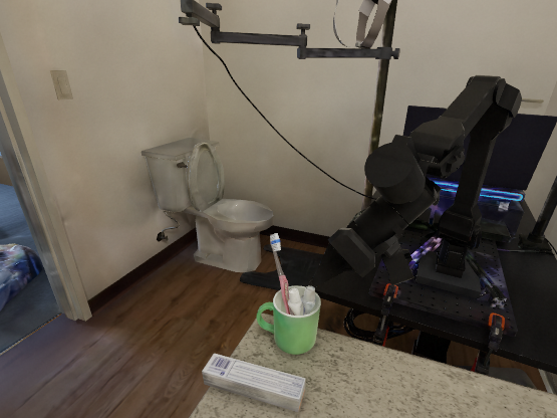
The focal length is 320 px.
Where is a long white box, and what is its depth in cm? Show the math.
Location: (277, 385)
Opposite edges: (204, 367), (304, 395)
Apparent size = √((304 - 204)² + (395 - 367)²) = 104 px
Physical size ≈ 14.6 cm
Depth = focal length · physical size / apparent size = 320 · 14.6 / 104 = 44.9 cm
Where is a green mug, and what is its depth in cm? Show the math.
Location: (296, 338)
Opposite edges: (255, 316), (318, 325)
Apparent size = √((318 - 255)² + (325 - 316)²) = 64 px
Physical size ≈ 10.3 cm
Depth = focal length · physical size / apparent size = 320 · 10.3 / 64 = 51.5 cm
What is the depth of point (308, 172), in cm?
231.1
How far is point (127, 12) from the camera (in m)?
1.588
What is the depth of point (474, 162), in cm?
63.1
